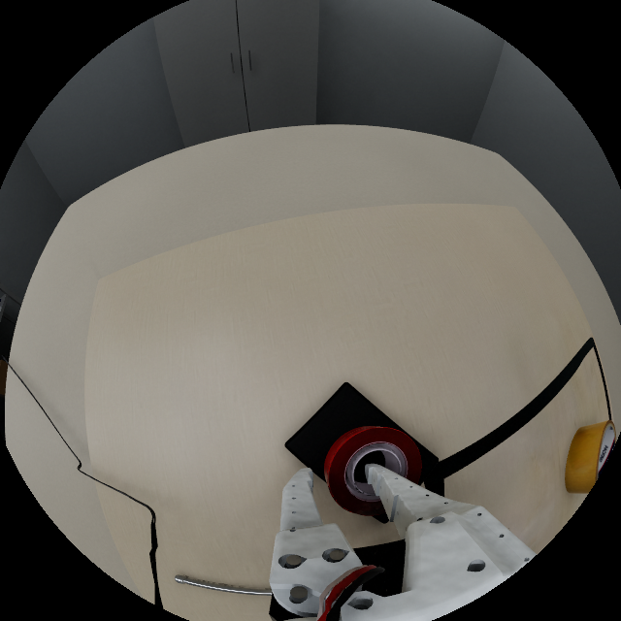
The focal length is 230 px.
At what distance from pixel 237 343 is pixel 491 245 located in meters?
0.33

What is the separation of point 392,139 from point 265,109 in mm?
1181

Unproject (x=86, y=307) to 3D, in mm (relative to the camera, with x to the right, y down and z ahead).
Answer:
(-286, -4, 195)

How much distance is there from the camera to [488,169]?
0.39 m

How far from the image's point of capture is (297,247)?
21.3 cm

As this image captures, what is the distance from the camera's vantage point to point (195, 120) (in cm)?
95.5

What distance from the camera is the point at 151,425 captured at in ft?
0.45

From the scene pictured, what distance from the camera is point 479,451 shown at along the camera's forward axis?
12.7 centimetres

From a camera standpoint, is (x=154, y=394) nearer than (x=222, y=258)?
Yes

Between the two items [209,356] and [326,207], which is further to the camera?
[326,207]

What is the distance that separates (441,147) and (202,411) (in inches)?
26.88

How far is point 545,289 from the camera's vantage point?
0.669 feet

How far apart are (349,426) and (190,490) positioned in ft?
0.42

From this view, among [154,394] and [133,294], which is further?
[133,294]

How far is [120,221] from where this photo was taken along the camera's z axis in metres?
0.27

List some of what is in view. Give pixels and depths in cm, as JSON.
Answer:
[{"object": "small red tape roll", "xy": [405, 459], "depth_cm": 10.3}]

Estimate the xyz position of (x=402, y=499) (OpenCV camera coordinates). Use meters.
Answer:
(0.036, 0.073, 0.063)

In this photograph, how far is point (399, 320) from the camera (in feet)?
0.59
